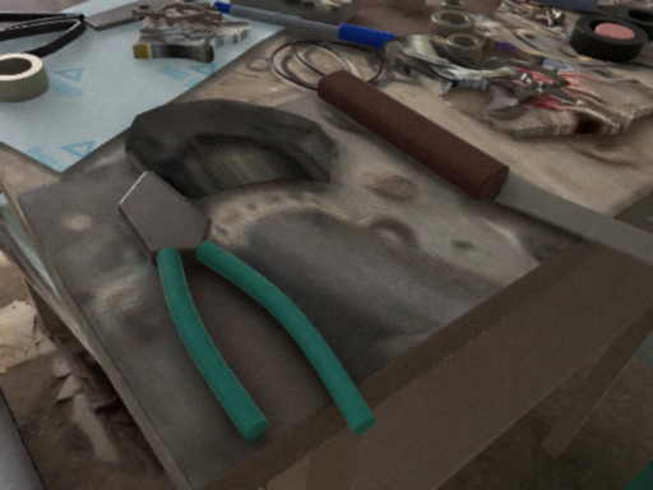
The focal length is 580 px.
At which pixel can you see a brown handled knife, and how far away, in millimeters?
(468, 160), 302 millimeters

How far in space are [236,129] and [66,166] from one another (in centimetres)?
8.8

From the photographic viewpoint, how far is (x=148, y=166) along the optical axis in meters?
0.294

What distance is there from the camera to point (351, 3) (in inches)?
17.47

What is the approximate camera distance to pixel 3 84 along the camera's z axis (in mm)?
323

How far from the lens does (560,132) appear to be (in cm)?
35.6

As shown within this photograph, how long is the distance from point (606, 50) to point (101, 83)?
35.5 cm

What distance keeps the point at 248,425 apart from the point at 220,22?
0.304 metres

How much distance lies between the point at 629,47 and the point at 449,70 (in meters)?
0.144

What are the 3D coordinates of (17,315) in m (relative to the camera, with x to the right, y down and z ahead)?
(-0.678, 0.155, 1.268)

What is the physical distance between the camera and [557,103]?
368mm

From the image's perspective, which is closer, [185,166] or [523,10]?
[185,166]

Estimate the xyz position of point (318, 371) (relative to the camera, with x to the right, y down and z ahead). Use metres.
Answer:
(-0.003, 0.047, 0.213)

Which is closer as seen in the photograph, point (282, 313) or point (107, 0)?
point (282, 313)

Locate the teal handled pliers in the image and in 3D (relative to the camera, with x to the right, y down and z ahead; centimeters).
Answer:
(143, 206), at (-8.3, -1.8, 26.4)

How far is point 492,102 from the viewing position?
371 millimetres

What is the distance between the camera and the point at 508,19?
470 millimetres

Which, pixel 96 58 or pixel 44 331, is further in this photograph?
pixel 44 331

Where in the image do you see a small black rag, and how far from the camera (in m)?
(222, 130), 0.306 m

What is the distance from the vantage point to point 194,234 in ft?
0.833
